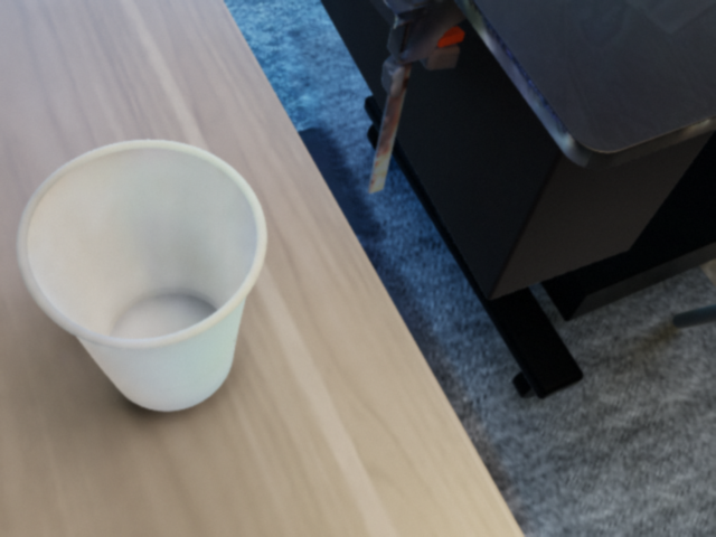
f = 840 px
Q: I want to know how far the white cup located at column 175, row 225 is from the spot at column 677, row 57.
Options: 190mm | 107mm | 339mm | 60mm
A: 339mm
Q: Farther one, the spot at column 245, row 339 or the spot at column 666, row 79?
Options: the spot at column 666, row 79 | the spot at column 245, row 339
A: the spot at column 666, row 79
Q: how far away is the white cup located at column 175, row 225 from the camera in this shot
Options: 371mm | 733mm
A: 371mm
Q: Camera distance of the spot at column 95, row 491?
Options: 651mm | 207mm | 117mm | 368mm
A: 368mm
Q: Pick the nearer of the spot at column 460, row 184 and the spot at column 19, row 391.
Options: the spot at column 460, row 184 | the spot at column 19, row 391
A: the spot at column 19, row 391
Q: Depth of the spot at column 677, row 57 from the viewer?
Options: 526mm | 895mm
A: 526mm
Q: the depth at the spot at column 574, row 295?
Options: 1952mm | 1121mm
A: 1121mm
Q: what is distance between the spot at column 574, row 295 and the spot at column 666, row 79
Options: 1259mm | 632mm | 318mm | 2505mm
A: 632mm
